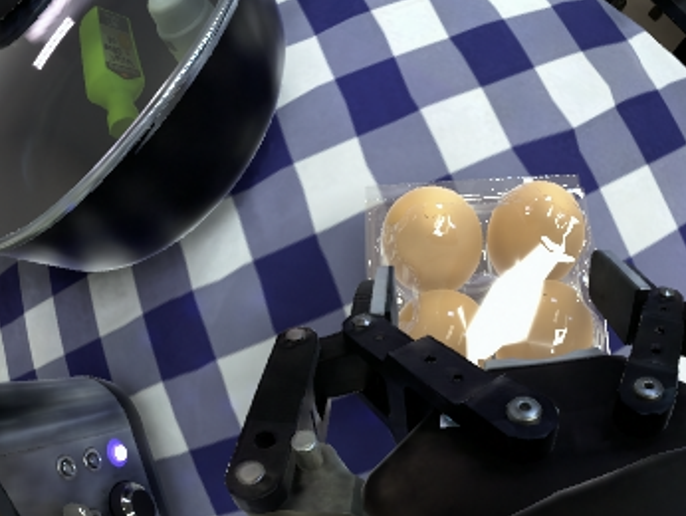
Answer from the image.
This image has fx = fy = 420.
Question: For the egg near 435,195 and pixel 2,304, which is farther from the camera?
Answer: pixel 2,304

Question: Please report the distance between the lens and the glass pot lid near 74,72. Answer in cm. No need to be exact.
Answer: 14 cm

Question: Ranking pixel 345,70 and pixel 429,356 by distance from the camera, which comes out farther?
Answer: pixel 345,70

